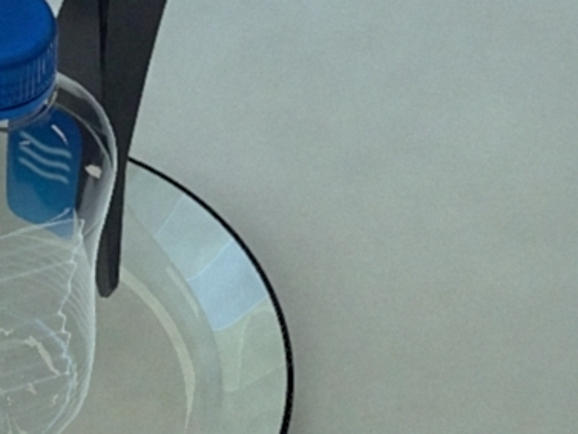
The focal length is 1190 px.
Is pixel 54,66 less than 10 cm away from where the picture was taken? (Y/N)
Answer: N.
farther from camera: pixel 218,401 than pixel 422,117? (Y/N)
Answer: N.
Roughly how far is pixel 495,379 from pixel 54,66 in the actual scene (cm)? Leave out the unit.
Answer: 21.7
Which of the two, pixel 422,152 or pixel 348,411, is further from the camera?
Answer: pixel 422,152
Is pixel 420,318 more distant from the camera than 60 cm? (Y/N)
Answer: N.
Depth estimate for pixel 495,379, please. (Unit: cm) Leave out the unit.
Answer: 41.9
